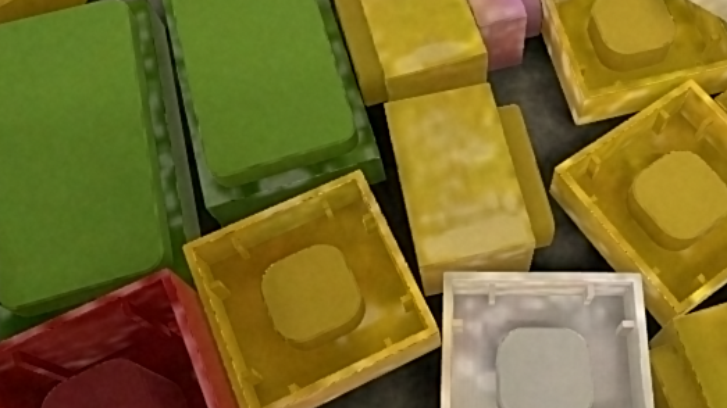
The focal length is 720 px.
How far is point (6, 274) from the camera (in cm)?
11.5
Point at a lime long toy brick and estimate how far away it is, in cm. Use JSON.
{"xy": [246, 114], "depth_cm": 12.8}
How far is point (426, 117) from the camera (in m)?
0.12
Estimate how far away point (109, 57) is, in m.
0.13
